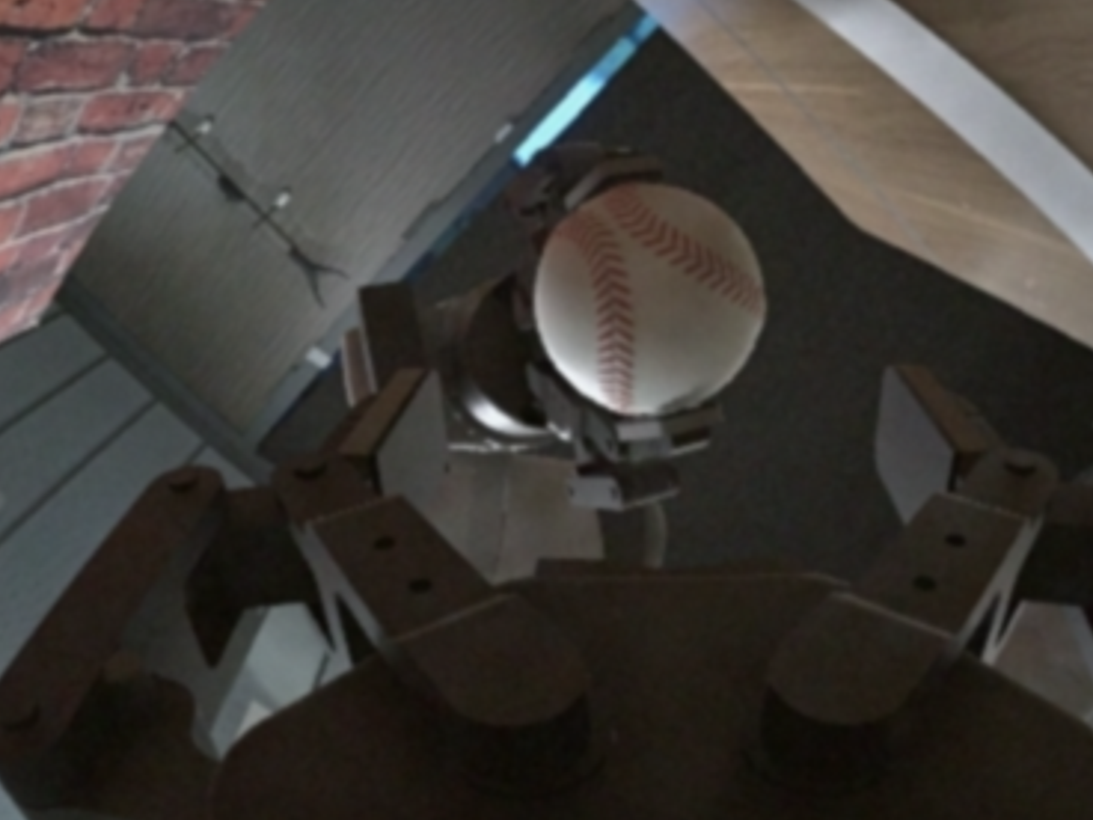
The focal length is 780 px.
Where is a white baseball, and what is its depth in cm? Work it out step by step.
Pixel: (637, 295)
Endpoints: (535, 298), (766, 298)
Span in the image = 766 - 535 = 231 px
Physical span ≈ 7.0 cm
Depth = focal length × physical span / span in the image = 780 × 7.0 / 231 = 23.6 cm
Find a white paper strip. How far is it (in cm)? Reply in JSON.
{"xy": [1017, 144], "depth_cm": 30.2}
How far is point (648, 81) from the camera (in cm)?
187.7
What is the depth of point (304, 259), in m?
1.938
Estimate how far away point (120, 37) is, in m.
0.645
